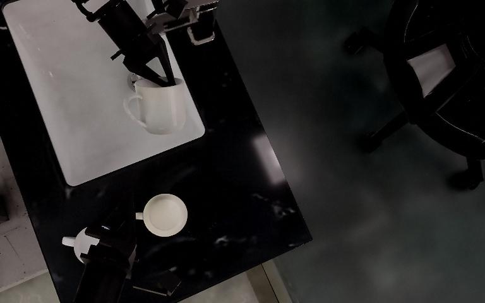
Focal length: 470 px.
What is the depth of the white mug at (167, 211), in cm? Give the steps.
True size ≈ 7.9 cm
Endpoints: (149, 230), (180, 199)
Apparent size = sqrt((180 - 149)^2 + (230 - 199)^2) = 44 px
Depth = focal length * true size / apparent size = 470 * 7.9 / 44 = 84.4 cm
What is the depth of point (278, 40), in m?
1.636
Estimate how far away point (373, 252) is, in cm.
154.3
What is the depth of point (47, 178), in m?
0.944
